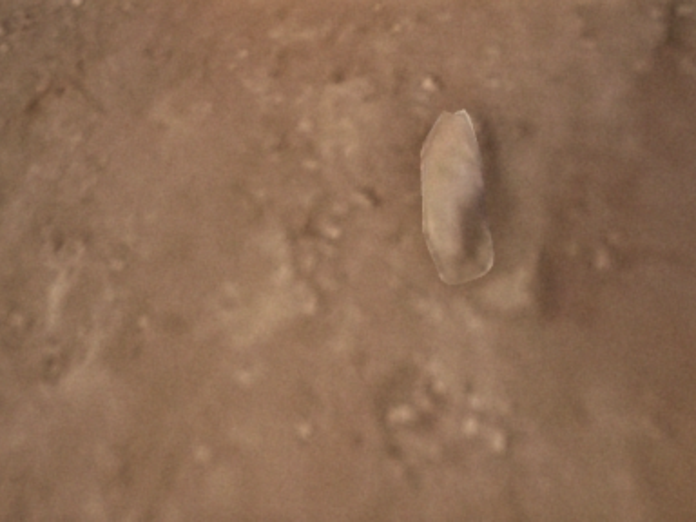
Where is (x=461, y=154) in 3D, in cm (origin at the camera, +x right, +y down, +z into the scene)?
(2.3, -2.2, 7.6)

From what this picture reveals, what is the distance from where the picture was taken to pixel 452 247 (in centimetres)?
7.4

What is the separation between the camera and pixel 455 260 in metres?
0.074

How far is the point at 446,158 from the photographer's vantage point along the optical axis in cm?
7.5

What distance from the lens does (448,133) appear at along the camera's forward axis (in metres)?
0.076

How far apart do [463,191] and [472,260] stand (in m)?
0.014

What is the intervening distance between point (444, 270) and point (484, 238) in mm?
10

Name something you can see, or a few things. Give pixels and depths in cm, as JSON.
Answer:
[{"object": "pebble", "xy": [444, 187], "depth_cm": 7.3}]

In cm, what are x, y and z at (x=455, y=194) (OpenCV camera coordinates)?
(2.1, -1.3, 7.2)

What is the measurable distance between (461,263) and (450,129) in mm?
28

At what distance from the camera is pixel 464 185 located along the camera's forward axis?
7.3 cm

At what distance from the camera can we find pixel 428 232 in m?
0.075

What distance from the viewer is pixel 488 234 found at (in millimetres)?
74

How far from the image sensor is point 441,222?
0.073 metres
